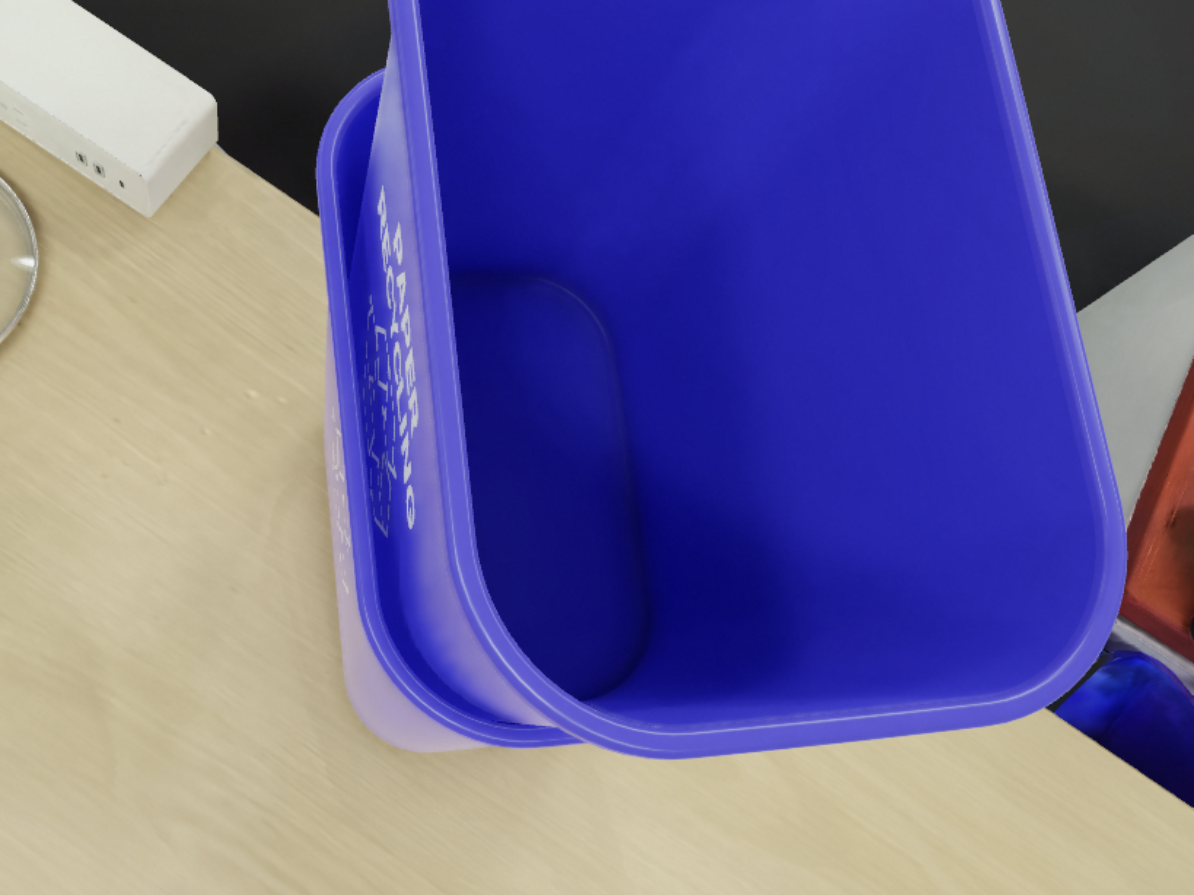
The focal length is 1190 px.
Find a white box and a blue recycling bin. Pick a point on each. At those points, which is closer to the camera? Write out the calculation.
White box: pixel (105, 76), depth ~ 75.3 cm
Blue recycling bin: pixel (391, 710), depth ~ 53.4 cm
Depths: 53.4 < 75.3
Closer to the camera: blue recycling bin
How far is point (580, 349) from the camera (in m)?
0.660
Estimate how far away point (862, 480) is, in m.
0.455
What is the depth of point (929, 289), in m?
0.415
